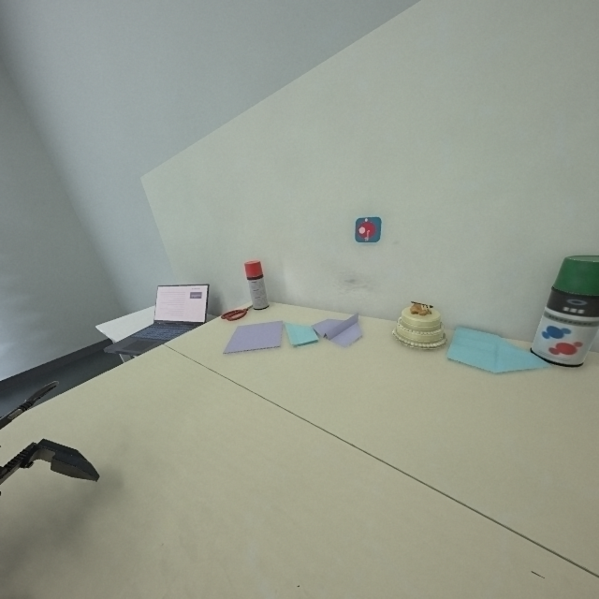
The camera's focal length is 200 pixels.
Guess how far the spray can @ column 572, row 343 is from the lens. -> about 33.1 cm
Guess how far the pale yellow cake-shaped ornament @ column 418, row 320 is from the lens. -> about 42.9 cm
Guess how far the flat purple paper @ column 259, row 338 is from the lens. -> about 55.3 cm
